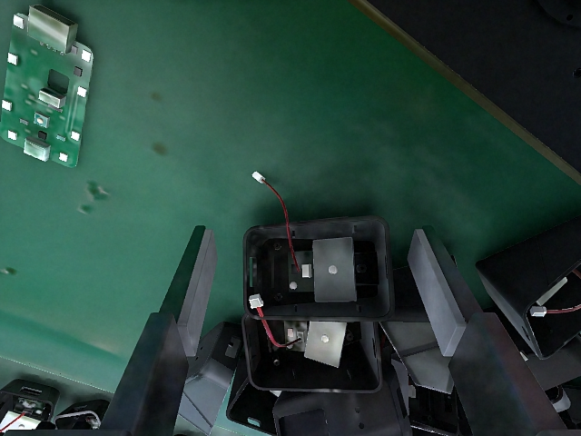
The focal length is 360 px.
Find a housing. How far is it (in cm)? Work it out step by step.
Location: (309, 282)
Edge pixels: (242, 245), (391, 250)
Span in the image = sqrt((391 - 242)^2 + (250 - 245)^2) = 149 px
True span: about 6.6 cm
Distance = focal length * true span / span in the image = 360 * 6.6 / 149 = 15.9 cm
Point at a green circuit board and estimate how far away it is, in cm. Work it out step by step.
Location: (28, 95)
Edge pixels: (5, 78), (88, 91)
Span in the image = sqrt((88 - 5)^2 + (91 - 78)^2) = 84 px
True span: about 3.1 cm
Distance = focal length * true span / span in the image = 360 * 3.1 / 84 = 13.3 cm
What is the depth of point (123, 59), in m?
0.136
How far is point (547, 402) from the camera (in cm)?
8.7
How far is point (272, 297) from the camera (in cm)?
17.4
